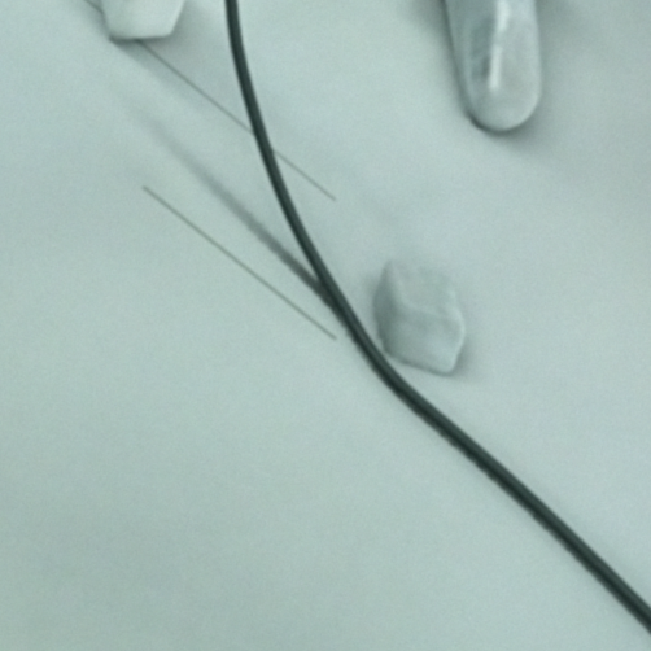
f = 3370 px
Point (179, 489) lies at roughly 1.46m from the camera.
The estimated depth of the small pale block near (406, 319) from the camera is 1.52m.
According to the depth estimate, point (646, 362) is 1.55m from the camera.
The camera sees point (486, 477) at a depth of 1.49m.
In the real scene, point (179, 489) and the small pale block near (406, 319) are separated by 0.14m, point to point.
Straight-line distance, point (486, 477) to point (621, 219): 0.18m.
